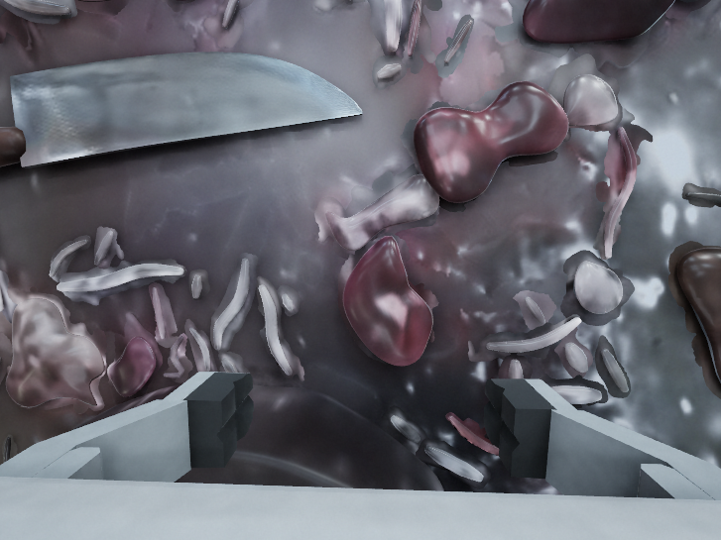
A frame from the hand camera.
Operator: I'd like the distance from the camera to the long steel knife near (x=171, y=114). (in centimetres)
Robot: 16.1 centimetres
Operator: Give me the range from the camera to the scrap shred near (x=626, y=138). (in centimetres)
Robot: 15.2 centimetres
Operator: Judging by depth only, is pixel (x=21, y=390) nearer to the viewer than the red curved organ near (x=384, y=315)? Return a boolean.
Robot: false
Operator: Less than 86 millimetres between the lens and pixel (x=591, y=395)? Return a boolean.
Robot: false
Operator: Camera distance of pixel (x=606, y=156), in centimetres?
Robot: 15.6 centimetres
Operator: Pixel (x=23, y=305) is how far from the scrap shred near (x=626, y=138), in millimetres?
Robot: 379 millimetres
